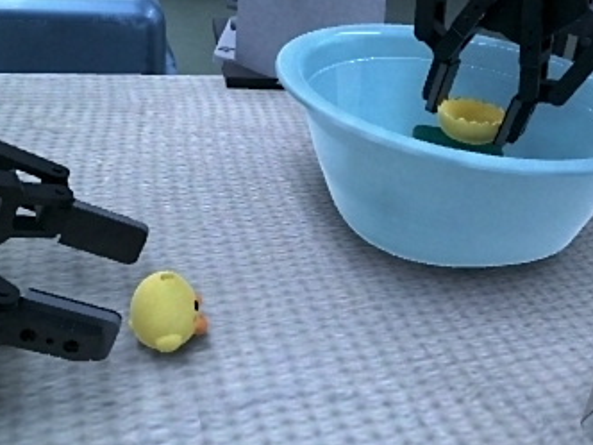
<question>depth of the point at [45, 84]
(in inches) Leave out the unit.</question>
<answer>23.8</answer>
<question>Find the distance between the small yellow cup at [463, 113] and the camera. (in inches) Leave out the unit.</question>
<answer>18.2</answer>
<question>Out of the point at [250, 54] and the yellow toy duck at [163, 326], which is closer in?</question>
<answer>yellow toy duck at [163, 326]</answer>
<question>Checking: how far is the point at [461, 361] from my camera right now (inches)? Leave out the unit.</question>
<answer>13.5</answer>
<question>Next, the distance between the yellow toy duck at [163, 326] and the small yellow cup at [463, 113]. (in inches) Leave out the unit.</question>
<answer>10.1</answer>
